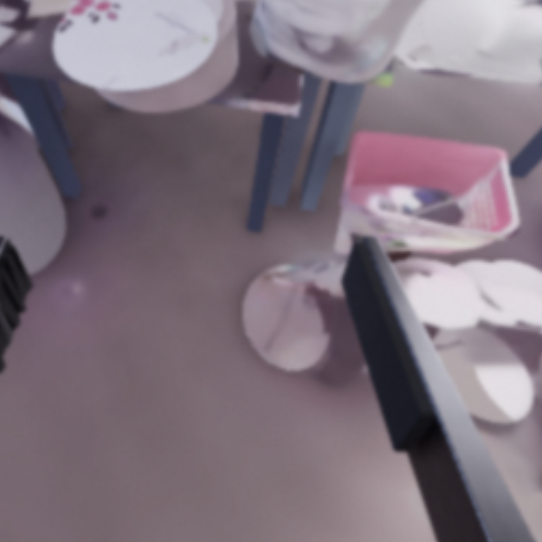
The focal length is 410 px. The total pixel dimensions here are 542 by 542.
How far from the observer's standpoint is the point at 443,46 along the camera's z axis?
564 millimetres

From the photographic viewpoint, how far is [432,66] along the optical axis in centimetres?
55.3

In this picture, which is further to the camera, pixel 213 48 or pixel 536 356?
pixel 536 356

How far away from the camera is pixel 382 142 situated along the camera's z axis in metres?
0.927

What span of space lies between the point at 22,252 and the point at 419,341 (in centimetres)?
91.8

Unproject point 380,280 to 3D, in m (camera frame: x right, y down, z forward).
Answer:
(0.027, -0.001, 0.116)

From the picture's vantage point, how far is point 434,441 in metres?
0.098

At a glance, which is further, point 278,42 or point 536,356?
point 536,356

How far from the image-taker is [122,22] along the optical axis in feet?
1.387

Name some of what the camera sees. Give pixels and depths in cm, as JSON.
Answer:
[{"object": "white paper disc", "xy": [142, 22], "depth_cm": 42.6}, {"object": "pink plastic crate", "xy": [410, 209], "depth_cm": 100.7}]

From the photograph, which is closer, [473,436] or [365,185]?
[473,436]

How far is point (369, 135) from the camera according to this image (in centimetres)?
91.2

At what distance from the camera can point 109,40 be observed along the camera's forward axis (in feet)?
1.349

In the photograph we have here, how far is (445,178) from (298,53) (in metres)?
0.633

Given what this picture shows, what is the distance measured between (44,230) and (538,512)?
1049 millimetres

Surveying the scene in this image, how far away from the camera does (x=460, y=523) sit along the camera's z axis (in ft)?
0.303

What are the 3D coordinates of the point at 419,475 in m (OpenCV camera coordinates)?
(0.029, 0.039, 0.106)

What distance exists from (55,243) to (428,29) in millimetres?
865
